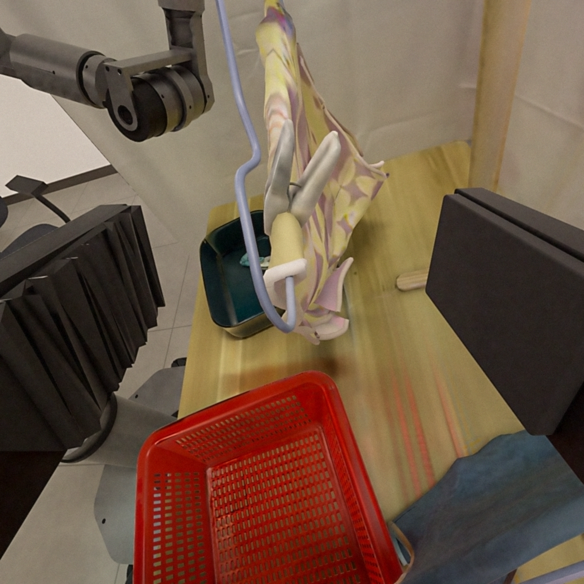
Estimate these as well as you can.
the office chair at (x=26, y=183) distance to camera - 1.371 meters
farther from viewpoint the light grey clothespin at (x=306, y=189) vs the wooden drying rack at (x=506, y=42) - the wooden drying rack
depth of the red plastic basket at (x=315, y=395) - 0.411 meters
